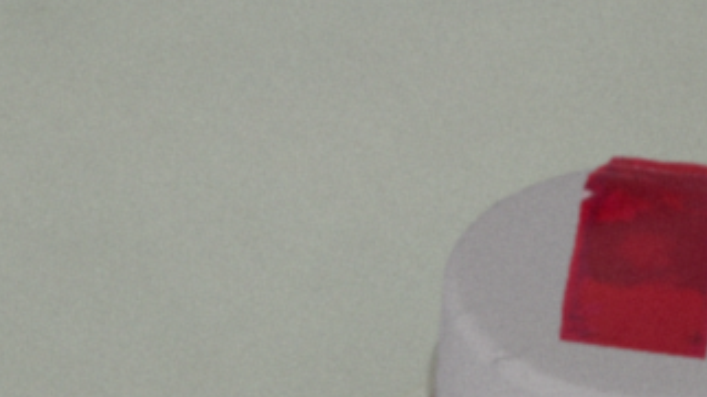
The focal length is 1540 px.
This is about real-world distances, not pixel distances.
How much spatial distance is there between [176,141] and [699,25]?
18.5 cm

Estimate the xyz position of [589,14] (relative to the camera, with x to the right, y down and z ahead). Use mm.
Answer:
(82, -65, 537)

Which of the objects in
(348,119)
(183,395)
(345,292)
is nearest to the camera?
(183,395)

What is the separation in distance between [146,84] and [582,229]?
378 millimetres

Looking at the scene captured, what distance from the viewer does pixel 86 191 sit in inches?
17.89

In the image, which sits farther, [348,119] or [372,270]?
[348,119]

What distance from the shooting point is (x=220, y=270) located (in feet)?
1.374

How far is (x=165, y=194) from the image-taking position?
45.2 cm

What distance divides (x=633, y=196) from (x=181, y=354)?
25.9cm

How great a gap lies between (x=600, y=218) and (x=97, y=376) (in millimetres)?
260

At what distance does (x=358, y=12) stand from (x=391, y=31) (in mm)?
19

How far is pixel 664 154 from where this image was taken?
18.03 inches

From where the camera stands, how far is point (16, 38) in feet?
1.762

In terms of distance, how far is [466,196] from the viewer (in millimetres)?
444

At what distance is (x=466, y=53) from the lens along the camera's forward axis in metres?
0.516

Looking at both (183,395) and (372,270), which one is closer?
(183,395)

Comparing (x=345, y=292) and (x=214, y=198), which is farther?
(x=214, y=198)

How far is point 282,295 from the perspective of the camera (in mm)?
408

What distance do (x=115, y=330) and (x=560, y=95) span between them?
0.170m

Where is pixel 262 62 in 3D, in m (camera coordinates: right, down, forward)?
(-0.030, -0.045, 0.516)

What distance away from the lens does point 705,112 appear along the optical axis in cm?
47.7

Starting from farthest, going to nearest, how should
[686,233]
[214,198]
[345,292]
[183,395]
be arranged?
1. [214,198]
2. [345,292]
3. [183,395]
4. [686,233]

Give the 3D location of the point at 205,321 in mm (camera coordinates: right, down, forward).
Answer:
(-38, 32, 400)
